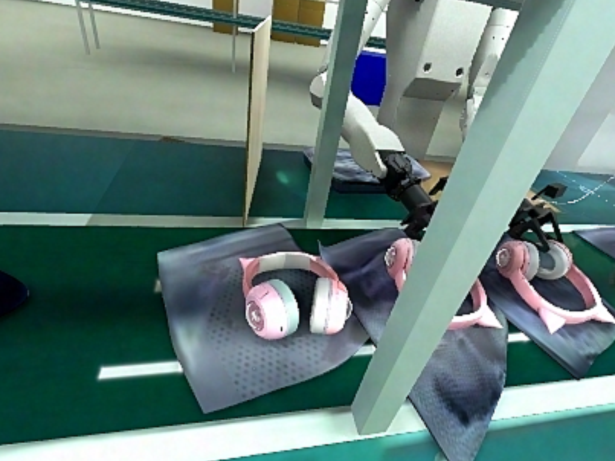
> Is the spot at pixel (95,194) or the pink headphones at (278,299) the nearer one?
the pink headphones at (278,299)
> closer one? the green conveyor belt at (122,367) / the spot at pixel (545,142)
the spot at pixel (545,142)
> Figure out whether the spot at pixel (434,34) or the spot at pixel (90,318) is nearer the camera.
the spot at pixel (90,318)
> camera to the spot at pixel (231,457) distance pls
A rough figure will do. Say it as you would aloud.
forty-one centimetres
